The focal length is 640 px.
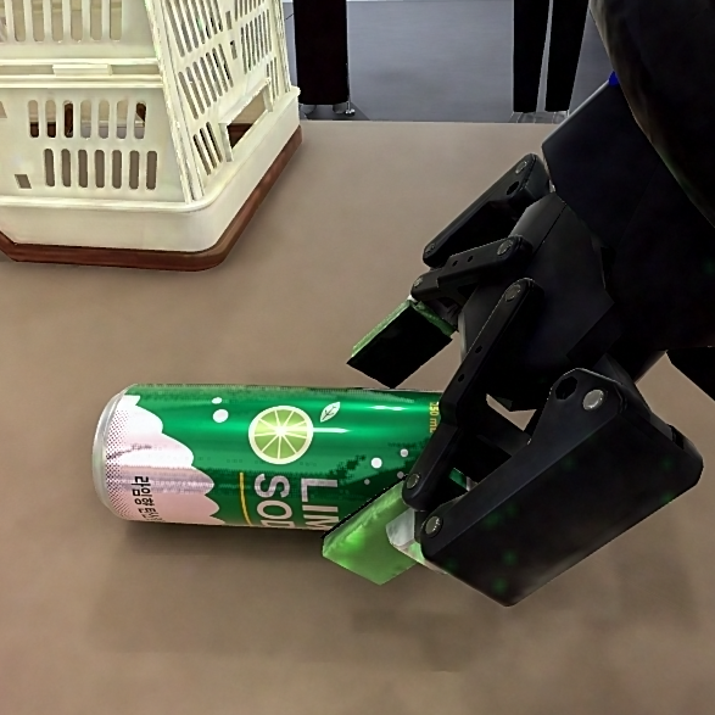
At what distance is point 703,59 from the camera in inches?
2.78

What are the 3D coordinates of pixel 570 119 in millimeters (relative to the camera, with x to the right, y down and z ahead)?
(52, -58, 157)

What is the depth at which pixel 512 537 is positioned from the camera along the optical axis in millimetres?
140

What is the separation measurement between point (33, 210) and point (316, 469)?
11.66 inches

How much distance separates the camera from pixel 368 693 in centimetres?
19.7

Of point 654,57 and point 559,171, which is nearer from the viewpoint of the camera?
point 654,57

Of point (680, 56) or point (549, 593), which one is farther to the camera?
point (549, 593)

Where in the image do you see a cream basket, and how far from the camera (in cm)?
[74, 24], 56.3 cm

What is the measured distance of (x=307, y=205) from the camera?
480mm

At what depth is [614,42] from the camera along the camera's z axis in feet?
0.26

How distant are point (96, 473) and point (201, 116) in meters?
0.26

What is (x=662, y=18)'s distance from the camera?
0.07 meters

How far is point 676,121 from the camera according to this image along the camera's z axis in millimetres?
73

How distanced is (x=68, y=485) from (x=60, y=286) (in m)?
0.18

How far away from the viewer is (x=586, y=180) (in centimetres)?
14.7

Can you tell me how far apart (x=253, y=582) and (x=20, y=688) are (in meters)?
0.08

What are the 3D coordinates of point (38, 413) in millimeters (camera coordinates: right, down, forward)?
(-153, 27, 306)

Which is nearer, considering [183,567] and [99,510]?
[183,567]
